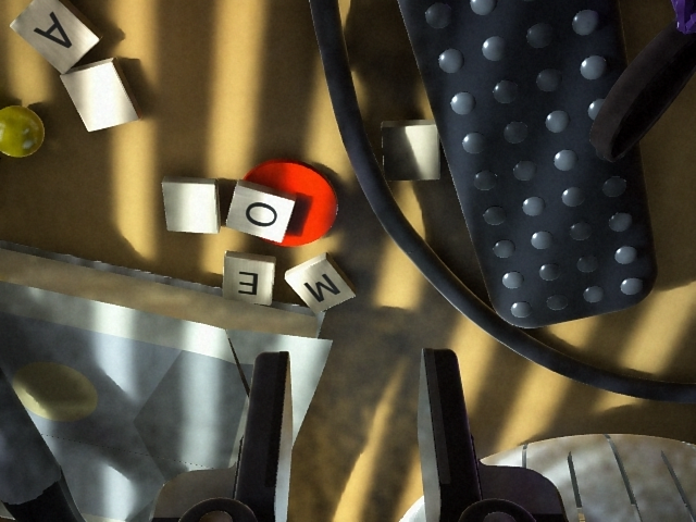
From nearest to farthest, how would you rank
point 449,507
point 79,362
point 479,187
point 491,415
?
point 449,507
point 479,187
point 79,362
point 491,415

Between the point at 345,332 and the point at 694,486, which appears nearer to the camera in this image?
the point at 694,486

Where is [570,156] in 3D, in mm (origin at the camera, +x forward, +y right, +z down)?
(242, 64, -30)

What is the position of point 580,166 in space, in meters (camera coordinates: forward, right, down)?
(0.246, 0.068, -0.028)

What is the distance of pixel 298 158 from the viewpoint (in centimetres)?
27.3

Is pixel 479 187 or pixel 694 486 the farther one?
pixel 694 486

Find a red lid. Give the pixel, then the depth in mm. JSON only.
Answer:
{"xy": [299, 178], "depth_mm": 273}

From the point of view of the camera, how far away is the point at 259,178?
0.274 metres

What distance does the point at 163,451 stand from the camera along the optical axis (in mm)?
333

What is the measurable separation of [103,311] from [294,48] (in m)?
0.113

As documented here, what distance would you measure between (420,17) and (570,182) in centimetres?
6.8

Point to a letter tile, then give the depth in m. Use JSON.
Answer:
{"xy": [272, 211], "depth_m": 0.276}

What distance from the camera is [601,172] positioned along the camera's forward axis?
247 mm

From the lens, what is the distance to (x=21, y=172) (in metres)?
0.281

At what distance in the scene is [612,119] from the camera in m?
0.196

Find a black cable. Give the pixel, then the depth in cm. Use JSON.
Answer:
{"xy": [371, 181], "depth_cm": 25.9}

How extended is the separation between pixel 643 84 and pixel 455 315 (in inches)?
5.38

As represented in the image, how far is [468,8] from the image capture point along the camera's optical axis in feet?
0.716

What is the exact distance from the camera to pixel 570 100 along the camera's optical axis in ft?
0.764

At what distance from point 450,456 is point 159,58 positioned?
6.69 inches

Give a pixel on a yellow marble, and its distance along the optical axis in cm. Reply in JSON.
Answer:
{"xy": [17, 131], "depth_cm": 25.5}
